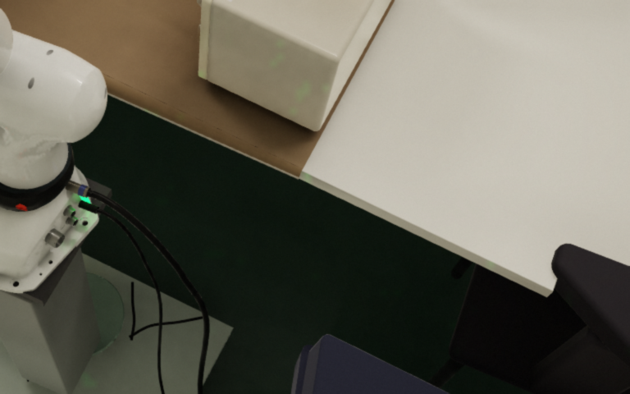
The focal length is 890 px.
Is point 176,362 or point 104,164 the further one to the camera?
point 104,164

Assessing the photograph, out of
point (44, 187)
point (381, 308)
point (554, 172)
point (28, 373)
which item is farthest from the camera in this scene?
point (381, 308)

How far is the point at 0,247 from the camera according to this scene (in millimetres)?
1240

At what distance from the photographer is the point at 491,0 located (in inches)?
59.68

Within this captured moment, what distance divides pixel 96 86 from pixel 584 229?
0.75 metres

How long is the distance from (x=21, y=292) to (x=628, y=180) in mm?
934

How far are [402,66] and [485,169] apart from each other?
8.52 inches

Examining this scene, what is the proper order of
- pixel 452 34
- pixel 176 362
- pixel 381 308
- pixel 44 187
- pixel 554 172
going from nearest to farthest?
pixel 44 187, pixel 554 172, pixel 452 34, pixel 176 362, pixel 381 308

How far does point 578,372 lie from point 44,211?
33.13 inches

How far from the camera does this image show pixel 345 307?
202.5cm

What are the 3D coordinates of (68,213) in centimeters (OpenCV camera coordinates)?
(-35.3, 2.4, 127.5)

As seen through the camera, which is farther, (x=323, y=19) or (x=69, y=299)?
(x=69, y=299)

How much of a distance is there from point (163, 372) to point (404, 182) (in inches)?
32.24

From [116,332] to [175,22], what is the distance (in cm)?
78.2

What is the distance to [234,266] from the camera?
6.663 feet

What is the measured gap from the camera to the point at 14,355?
167.6 cm

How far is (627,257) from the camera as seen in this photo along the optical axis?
1328 millimetres

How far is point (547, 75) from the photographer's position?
4.790 ft

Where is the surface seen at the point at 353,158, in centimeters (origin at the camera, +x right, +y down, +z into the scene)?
(5.7, -5.7, 133.6)

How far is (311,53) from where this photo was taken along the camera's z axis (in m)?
1.17

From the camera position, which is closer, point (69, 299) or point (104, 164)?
point (69, 299)

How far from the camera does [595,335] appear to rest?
4.230 feet

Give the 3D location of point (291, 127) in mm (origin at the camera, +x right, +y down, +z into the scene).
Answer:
(-35, -105, 1343)
